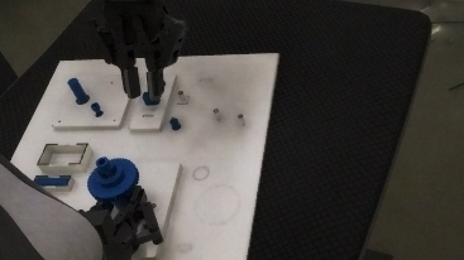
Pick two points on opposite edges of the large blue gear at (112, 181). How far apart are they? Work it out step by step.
Real span ~ 6.0 cm
Opposite edges: (91, 193), (136, 169)
Span in pixels = sqrt((136 - 91)**2 + (193 - 169)**2) = 51 px
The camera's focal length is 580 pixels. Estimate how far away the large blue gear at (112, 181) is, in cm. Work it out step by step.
Distance from the camera = focal length * real span / span in pixels = 580 * 6.0 / 51 = 68.2 cm
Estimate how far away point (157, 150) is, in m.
0.839
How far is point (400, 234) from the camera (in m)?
1.557
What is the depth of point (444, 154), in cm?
170.3
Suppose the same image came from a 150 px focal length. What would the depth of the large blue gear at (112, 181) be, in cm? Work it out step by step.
Distance from the camera = focal length * real span / span in pixels = 150 * 6.0 / 51 = 17.6 cm
